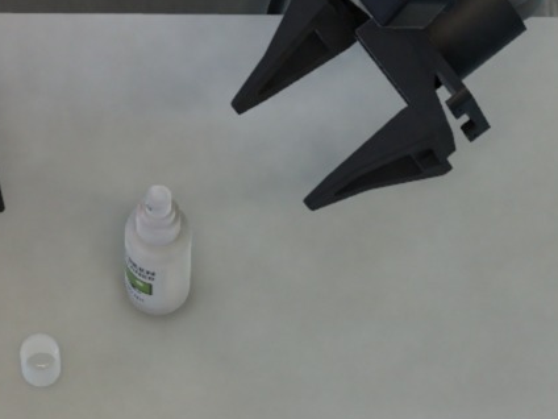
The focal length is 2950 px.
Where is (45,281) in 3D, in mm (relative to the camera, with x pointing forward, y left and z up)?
(1671, 132, -41)

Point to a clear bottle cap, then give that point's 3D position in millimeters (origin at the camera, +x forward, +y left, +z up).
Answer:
(37, 352), at (1624, 133, -78)

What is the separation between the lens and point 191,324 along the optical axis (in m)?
1.664

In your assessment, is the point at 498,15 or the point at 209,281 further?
the point at 209,281

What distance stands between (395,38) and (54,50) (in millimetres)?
293

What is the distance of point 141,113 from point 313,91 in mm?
102

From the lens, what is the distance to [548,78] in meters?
1.737

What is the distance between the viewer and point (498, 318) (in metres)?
1.673

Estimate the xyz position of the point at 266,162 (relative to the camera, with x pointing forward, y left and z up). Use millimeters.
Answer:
(1707, 7, 27)

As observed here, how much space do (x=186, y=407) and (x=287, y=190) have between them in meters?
0.145

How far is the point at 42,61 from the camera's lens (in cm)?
172.8

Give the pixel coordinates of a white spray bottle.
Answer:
(155,290)

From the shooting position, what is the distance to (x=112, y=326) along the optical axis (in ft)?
5.451

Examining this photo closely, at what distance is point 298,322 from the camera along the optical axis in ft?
5.469

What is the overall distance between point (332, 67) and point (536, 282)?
17.7 cm

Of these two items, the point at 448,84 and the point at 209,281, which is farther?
the point at 209,281

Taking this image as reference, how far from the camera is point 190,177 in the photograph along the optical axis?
170.1cm

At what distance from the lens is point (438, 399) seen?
1.651 meters
